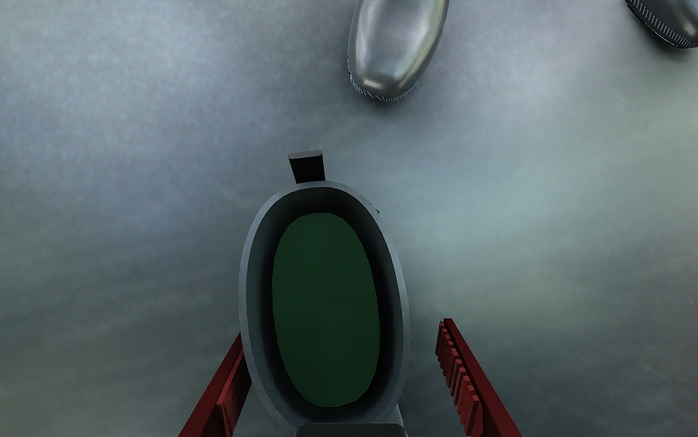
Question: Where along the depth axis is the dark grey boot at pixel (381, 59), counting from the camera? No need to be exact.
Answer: 22 centimetres from the camera.

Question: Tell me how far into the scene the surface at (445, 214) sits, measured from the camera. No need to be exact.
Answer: The camera is 25 centimetres from the surface at (445, 214).

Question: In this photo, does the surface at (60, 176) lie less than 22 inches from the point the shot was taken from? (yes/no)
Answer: yes

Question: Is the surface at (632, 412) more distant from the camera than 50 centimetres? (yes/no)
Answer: no

